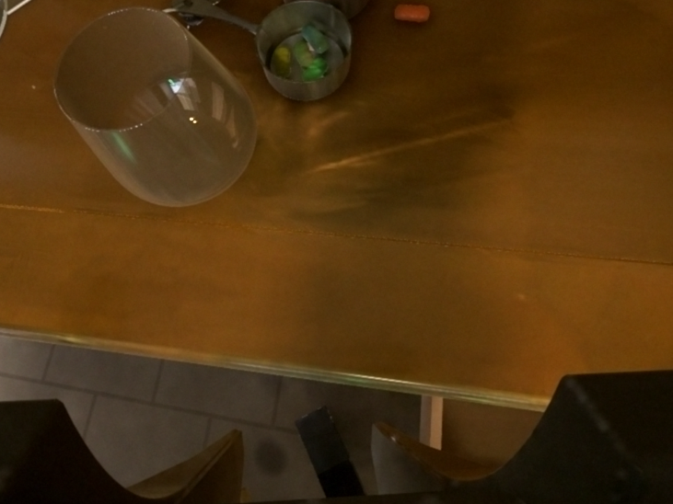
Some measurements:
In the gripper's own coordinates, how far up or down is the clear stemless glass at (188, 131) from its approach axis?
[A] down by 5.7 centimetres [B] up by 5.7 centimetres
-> B
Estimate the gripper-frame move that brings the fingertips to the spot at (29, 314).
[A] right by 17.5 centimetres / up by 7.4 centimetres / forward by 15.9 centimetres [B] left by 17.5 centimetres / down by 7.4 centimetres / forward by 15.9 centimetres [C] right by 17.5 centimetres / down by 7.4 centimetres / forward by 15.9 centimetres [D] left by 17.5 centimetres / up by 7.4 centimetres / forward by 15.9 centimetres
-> B
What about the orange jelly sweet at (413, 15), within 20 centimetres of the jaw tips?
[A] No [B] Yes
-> A
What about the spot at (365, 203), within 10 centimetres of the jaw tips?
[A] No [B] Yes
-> A
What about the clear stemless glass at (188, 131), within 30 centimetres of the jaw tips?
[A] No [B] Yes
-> B
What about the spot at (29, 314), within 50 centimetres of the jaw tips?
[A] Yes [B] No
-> A
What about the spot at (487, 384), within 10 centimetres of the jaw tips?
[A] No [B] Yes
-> A
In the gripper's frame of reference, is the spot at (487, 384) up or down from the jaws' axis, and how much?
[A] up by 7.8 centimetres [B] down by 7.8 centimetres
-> B
